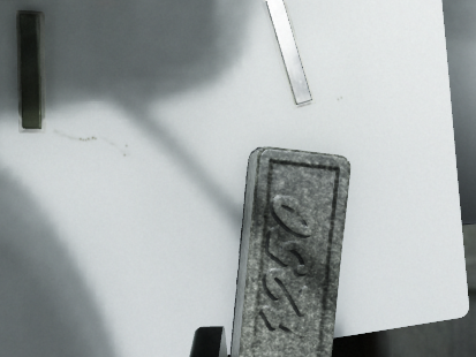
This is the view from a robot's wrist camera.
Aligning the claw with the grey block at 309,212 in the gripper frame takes 1.6 cm to the left and 2.8 cm down.
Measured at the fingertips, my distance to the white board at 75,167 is 25.4 cm.
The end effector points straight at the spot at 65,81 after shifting 14.3 cm to the left and 3.7 cm up.
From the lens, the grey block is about 37.2 cm away.
